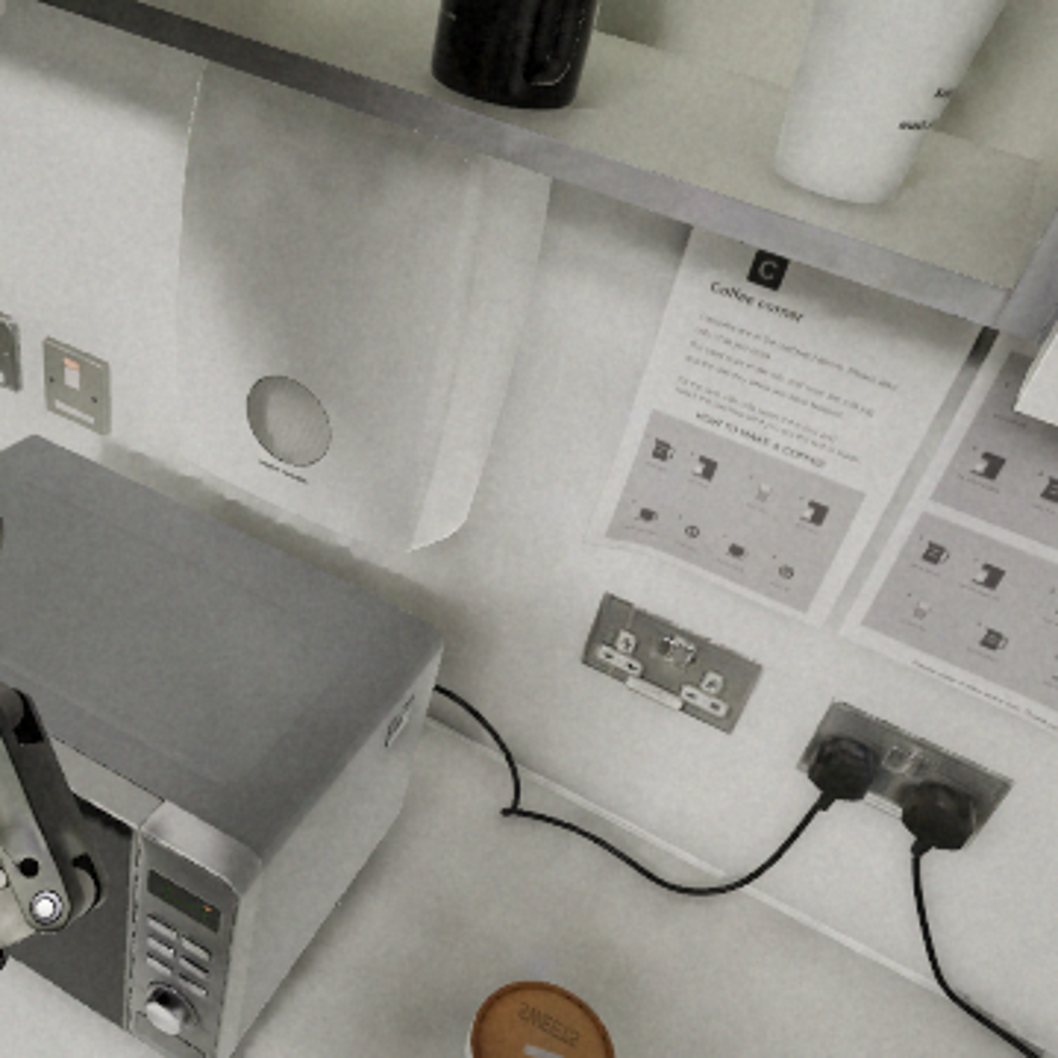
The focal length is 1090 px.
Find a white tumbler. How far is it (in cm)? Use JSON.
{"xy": [874, 51], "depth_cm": 47.5}
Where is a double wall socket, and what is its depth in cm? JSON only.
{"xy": [709, 677], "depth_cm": 94.1}
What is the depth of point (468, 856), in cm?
101.1
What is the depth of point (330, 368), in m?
0.814
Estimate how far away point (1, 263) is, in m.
1.128
